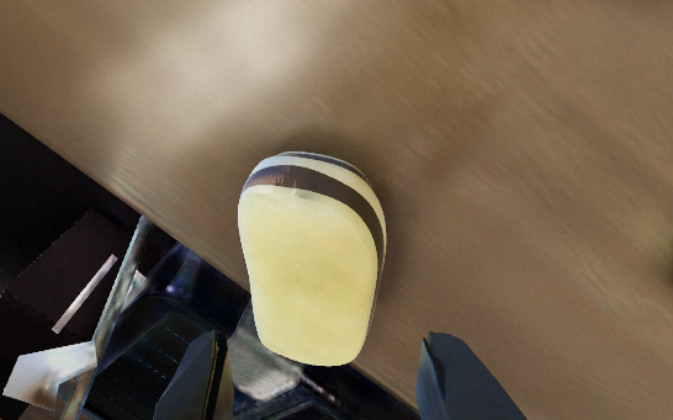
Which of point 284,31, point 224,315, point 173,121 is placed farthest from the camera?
point 224,315

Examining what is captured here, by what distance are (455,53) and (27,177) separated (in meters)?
0.24

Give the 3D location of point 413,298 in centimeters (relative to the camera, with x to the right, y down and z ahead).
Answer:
(3.2, 3.8, 18.9)

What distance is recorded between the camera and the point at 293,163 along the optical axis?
133 mm

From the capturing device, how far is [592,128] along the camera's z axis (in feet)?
0.42

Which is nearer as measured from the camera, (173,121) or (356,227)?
(356,227)

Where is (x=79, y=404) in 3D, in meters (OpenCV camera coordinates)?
(-0.122, 0.090, 0.194)

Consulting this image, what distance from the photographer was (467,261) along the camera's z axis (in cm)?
17.0

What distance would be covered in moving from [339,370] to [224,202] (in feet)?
0.37

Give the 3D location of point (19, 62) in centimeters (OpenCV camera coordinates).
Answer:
(-12.5, -5.8, 14.8)

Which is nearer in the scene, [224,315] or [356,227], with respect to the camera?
[356,227]

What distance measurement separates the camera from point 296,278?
139mm

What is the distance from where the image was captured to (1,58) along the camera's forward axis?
0.15 metres

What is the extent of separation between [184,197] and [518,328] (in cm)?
15.4

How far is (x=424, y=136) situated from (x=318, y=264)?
5.5 centimetres

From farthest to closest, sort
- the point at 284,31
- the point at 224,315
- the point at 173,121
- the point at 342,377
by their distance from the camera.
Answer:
the point at 342,377 → the point at 224,315 → the point at 173,121 → the point at 284,31

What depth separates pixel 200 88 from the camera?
0.465ft

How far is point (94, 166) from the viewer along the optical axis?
175mm

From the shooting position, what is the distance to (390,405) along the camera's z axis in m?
0.24

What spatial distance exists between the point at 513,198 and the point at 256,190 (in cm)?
8.8

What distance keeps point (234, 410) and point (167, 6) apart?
0.21 m

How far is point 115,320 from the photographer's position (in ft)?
0.66

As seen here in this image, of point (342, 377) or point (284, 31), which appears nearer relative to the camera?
point (284, 31)
